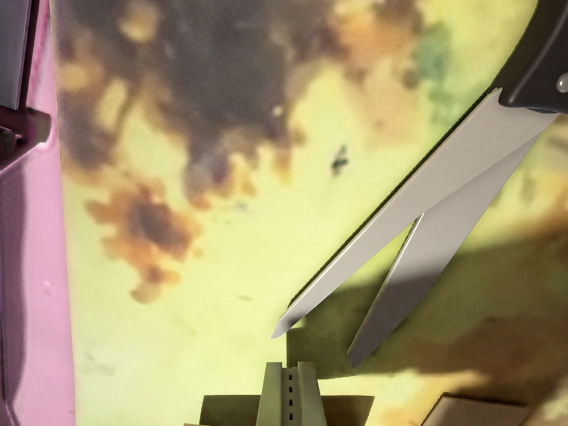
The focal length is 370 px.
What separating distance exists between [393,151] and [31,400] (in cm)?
15.9

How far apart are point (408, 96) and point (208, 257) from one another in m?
0.070

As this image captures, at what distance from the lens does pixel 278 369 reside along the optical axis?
10.9 cm

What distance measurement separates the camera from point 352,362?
11.9 cm

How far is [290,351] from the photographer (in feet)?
0.415

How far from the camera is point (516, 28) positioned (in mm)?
83

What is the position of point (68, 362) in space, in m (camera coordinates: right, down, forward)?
(-0.077, 0.053, 0.132)

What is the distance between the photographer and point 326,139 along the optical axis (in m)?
0.094

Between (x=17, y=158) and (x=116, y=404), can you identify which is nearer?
(x=17, y=158)

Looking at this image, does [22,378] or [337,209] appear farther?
[22,378]

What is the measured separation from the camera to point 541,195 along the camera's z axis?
3.97 inches

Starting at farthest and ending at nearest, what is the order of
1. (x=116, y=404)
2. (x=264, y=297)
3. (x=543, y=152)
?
1. (x=116, y=404)
2. (x=264, y=297)
3. (x=543, y=152)

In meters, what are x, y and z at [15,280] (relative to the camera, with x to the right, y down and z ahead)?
(-0.084, 0.021, 0.116)

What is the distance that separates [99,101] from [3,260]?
0.063 metres

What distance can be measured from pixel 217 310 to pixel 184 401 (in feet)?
0.151

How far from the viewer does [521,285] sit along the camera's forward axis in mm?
114

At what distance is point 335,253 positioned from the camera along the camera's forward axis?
0.109m
